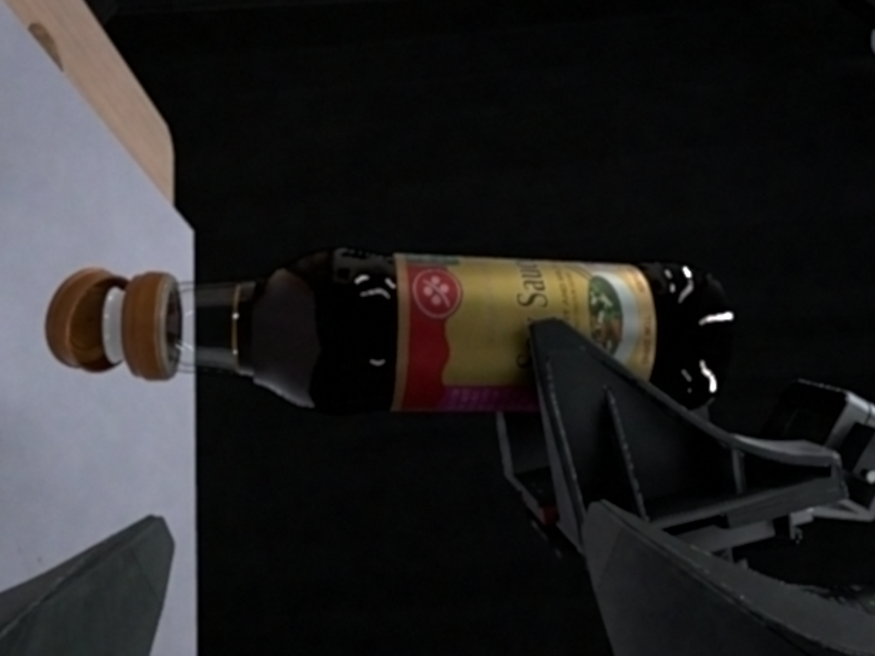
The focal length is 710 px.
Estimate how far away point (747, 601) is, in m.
0.089
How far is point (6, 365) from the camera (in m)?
0.360
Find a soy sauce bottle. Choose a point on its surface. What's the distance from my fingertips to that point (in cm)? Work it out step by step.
Where the fingertips would meet: pixel (376, 502), depth ≈ 14.3 cm
Soy sauce bottle: pixel (405, 340), depth ≈ 25.0 cm
Forward = object depth - fingertip depth = 25.0 - 14.3 = 10.7 cm
Right of the fingertips ≈ 0.5 cm
Down from the fingertips ≈ -3.7 cm
Total distance = sqrt(forward^2 + right^2 + down^2) = sqrt(10.7^2 + 0.5^2 + (-3.7)^2) = 11.3 cm
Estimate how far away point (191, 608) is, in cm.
63.1
